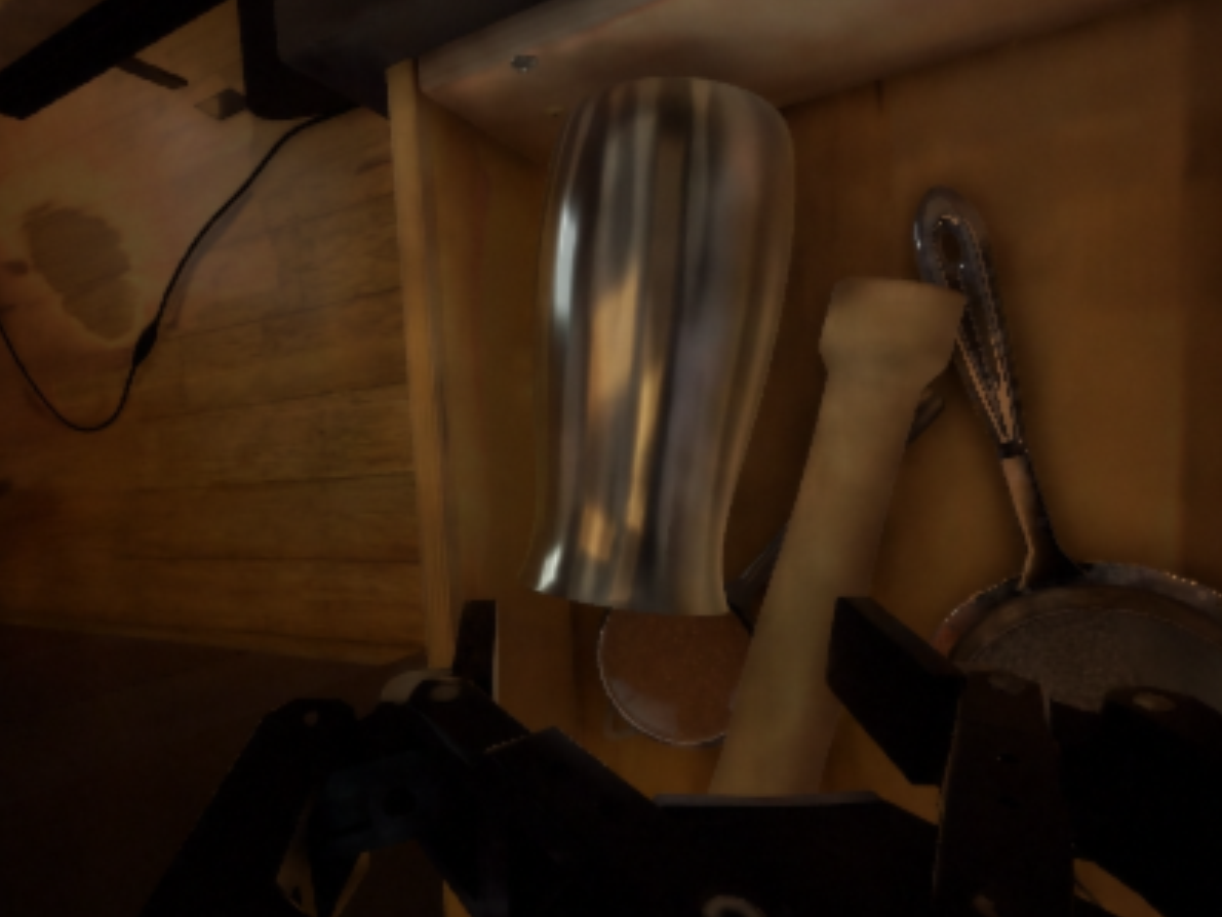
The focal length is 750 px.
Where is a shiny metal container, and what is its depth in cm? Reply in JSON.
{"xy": [700, 204], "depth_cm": 21.3}
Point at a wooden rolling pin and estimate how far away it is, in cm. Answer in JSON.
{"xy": [863, 404], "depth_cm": 23.3}
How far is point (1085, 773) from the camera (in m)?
0.112
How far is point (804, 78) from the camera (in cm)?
25.1
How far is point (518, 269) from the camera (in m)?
0.301
